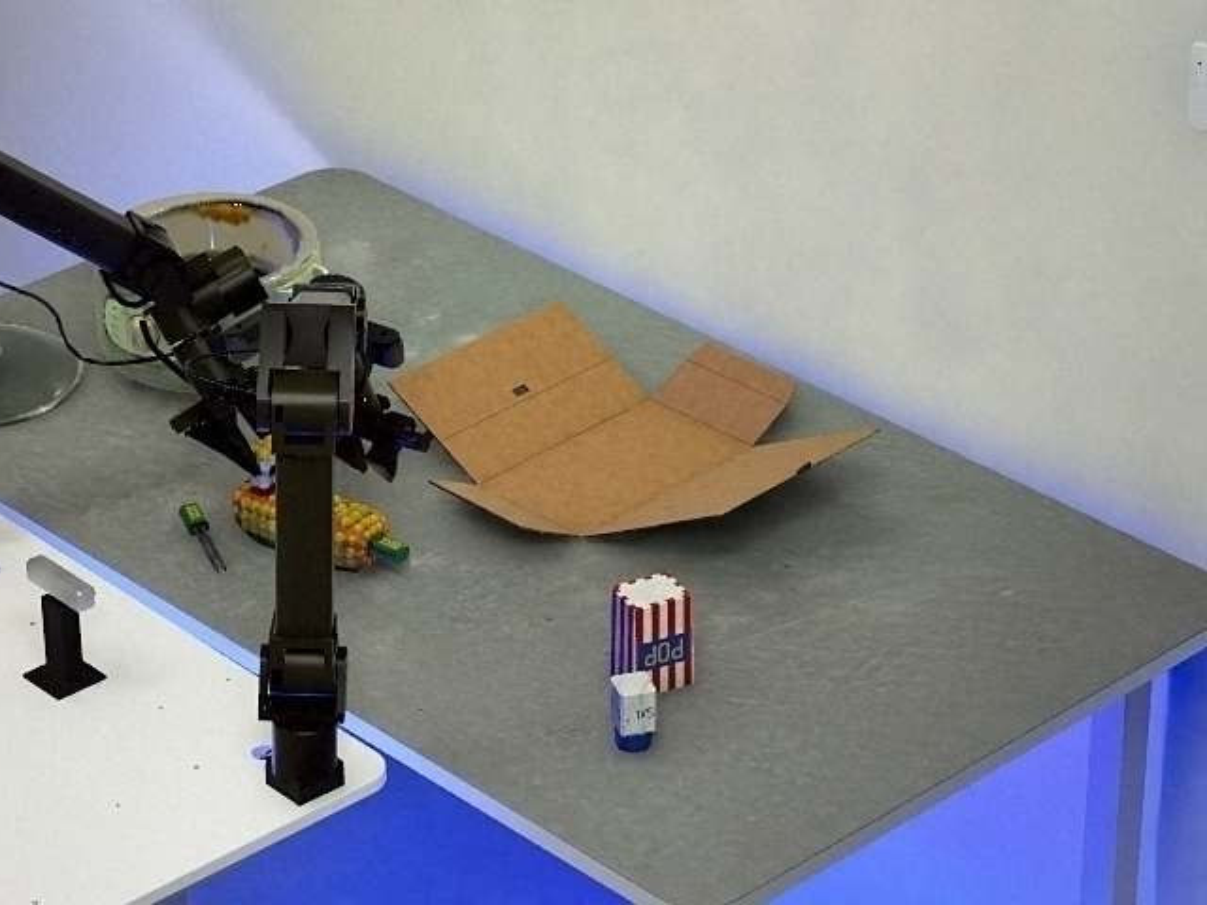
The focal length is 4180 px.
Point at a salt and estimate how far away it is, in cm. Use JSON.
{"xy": [625, 692], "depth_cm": 393.9}
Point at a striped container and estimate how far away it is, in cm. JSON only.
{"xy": [666, 621], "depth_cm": 402.9}
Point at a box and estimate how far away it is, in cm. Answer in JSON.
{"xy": [578, 421], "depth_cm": 452.0}
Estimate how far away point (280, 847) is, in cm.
517.3
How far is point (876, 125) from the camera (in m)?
4.388
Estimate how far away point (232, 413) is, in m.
4.263
